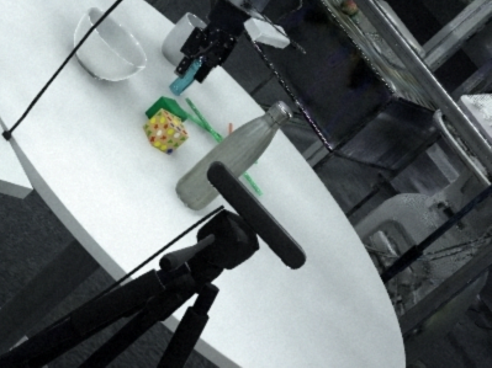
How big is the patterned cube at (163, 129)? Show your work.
True size ≈ 7.5 cm
Edge pixels: (151, 118), (180, 146)
Apparent size = √((180 - 151)² + (146 - 118)²) = 40 px
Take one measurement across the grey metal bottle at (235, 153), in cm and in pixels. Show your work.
True size ≈ 22.4 cm
Edge pixels: (182, 202), (273, 119)
Apparent size = √((273 - 182)² + (202 - 119)²) = 123 px
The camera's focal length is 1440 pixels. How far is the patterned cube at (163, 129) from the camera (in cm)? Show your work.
Distance = focal length × true size / apparent size = 1440 × 7.5 / 40 = 270.0 cm
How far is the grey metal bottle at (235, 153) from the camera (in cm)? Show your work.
Distance = focal length × true size / apparent size = 1440 × 22.4 / 123 = 262.2 cm
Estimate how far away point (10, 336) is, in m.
2.944
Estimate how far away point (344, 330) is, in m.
2.725
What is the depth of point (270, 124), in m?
2.534
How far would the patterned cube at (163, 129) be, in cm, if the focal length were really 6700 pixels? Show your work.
Distance = focal length × true size / apparent size = 6700 × 7.5 / 40 = 1256.2 cm
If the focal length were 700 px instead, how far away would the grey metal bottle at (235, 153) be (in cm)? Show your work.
Distance = focal length × true size / apparent size = 700 × 22.4 / 123 = 127.5 cm
